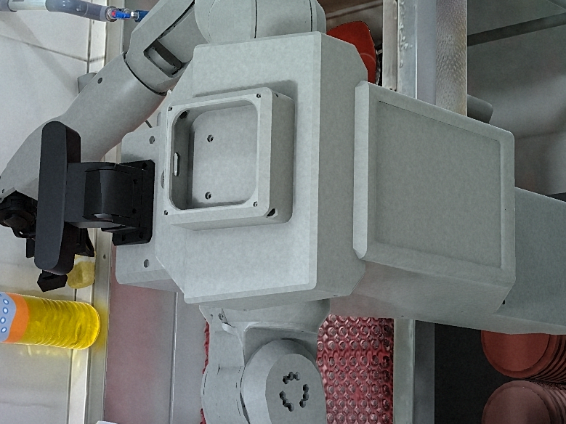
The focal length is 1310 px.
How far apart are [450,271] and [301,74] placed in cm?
28.1

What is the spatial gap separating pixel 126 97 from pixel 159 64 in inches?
2.85

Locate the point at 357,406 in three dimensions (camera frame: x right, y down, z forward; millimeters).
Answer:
(118, 312, 2102)

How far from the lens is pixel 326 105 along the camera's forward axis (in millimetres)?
1302

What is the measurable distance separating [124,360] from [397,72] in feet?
2.307

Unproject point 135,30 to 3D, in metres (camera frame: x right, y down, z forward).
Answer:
(-0.226, -0.277, 2.004)

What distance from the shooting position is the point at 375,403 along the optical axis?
6.850ft

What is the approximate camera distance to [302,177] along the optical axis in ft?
4.218

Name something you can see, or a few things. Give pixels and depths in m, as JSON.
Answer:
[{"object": "red perforated mat", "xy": [359, 392], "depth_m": 2.103}, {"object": "yellow soap bottle", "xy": [4, 314], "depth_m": 2.153}]

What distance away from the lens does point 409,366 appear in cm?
203.0

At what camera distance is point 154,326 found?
94.04 inches

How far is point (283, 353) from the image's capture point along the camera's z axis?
1.489 m

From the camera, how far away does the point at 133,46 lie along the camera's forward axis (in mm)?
2009

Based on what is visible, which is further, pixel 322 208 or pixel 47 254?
pixel 47 254

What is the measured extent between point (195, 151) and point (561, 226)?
0.755m

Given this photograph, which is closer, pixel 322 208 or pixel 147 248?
pixel 322 208

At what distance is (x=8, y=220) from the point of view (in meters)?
2.118

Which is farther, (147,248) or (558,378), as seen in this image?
(558,378)
